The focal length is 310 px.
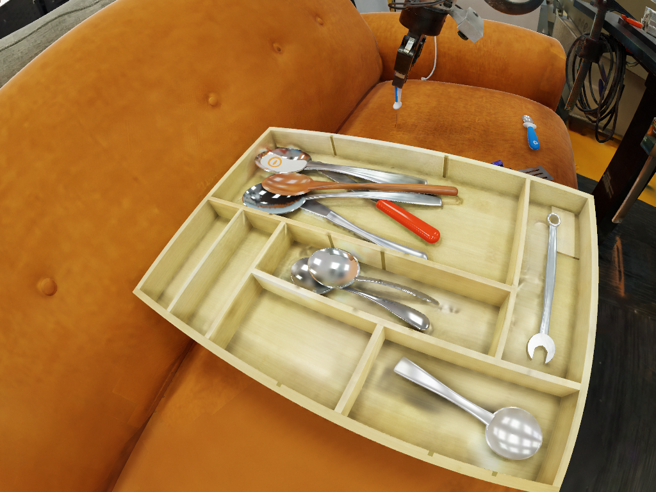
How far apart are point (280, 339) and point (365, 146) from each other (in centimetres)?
25.1

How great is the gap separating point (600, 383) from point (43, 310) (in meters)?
1.208

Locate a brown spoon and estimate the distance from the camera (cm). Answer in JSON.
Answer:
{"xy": [295, 181], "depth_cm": 37.7}

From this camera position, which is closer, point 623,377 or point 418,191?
point 418,191

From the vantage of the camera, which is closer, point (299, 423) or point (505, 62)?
point (299, 423)

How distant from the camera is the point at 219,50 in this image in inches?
15.69

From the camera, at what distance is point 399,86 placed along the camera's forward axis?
528 mm

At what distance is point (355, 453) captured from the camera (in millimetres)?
301

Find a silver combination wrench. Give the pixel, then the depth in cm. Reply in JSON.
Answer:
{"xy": [549, 273], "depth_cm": 24.9}

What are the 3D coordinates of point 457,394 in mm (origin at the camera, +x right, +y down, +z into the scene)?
(100, 115, 208)

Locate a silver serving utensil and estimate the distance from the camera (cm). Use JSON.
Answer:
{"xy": [274, 200], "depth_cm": 38.2}

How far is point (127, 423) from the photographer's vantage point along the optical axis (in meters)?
0.338

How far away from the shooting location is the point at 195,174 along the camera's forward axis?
1.302ft

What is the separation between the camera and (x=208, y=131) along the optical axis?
1.315ft

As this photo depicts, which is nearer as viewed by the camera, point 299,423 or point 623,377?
point 299,423

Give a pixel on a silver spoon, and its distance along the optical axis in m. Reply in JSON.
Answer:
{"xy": [321, 267], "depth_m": 0.309}

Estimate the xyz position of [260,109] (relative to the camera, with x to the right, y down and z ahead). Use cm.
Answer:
(-10.8, -21.9, 45.9)

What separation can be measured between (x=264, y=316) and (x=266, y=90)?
0.369 m

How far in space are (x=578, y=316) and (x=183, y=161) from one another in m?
0.491

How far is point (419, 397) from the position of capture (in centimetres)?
22.4

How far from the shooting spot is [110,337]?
0.309 metres
